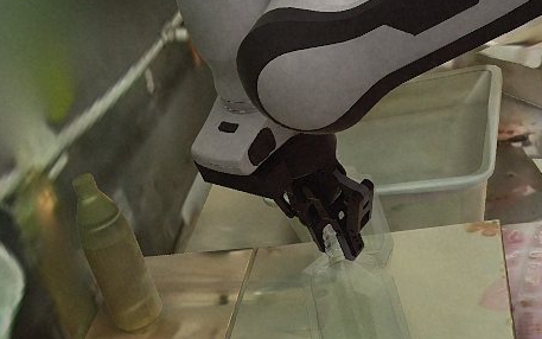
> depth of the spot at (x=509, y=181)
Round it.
1.5 m
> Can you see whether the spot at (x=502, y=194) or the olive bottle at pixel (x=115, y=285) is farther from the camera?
The spot at (x=502, y=194)
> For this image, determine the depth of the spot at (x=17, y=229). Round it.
1.2 m
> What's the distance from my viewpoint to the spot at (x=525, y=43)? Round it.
1.6 m
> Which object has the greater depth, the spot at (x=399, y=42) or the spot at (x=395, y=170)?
The spot at (x=395, y=170)
